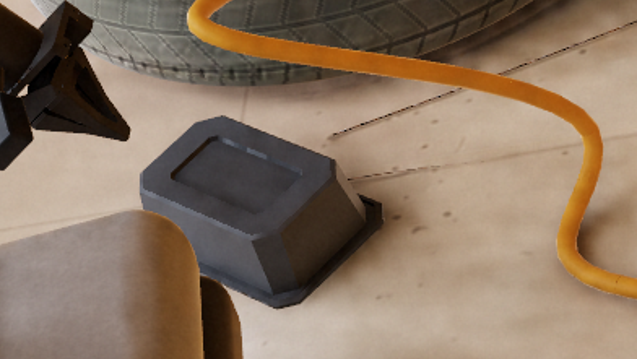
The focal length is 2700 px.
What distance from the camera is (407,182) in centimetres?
209.3

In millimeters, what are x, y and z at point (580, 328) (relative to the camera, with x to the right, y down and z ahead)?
(186, 106, 1914)

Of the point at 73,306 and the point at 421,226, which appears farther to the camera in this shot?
the point at 421,226

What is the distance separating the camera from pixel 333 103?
2.197 meters

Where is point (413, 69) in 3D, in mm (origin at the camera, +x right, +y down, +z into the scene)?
(67, -78, 1907)

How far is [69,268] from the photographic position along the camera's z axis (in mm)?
1801

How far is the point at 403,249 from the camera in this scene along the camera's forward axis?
2034 millimetres

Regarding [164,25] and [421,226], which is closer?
[421,226]

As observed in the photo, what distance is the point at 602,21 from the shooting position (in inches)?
85.71

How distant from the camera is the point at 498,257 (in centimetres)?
199.7

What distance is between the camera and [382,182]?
2.101 m

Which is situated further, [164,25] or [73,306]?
[164,25]

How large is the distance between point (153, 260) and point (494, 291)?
29.7 centimetres

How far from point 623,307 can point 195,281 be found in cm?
31.5

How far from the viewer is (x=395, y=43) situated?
7.098 ft

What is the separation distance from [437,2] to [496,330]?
1.071 feet

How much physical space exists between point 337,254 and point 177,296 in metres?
0.289
